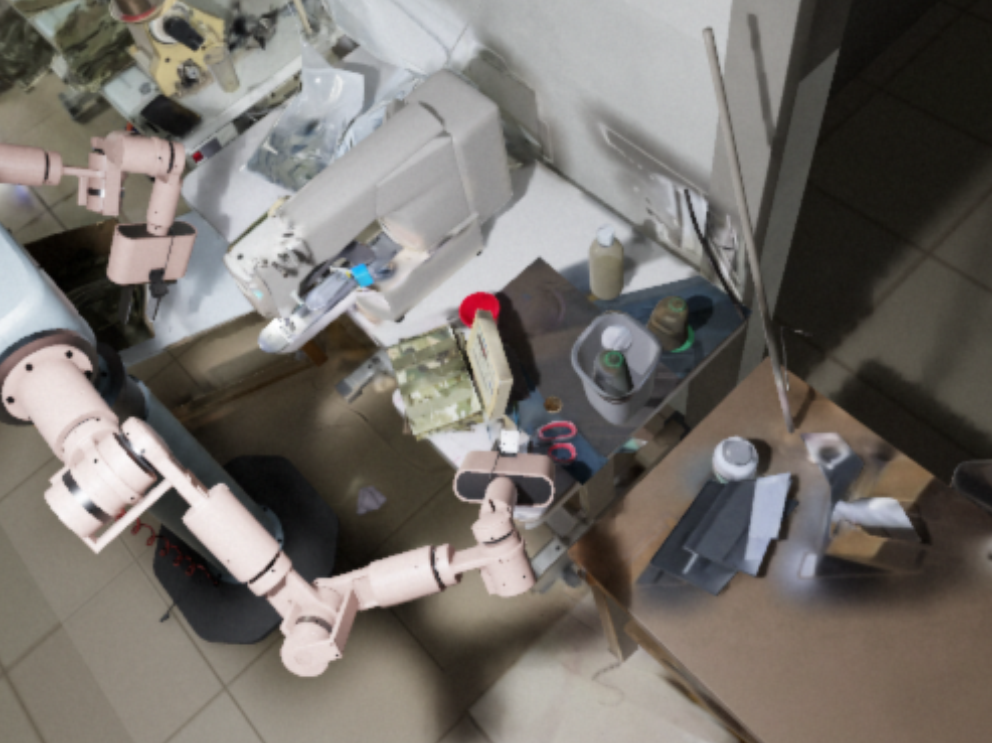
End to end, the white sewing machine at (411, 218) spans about 0.61 m.
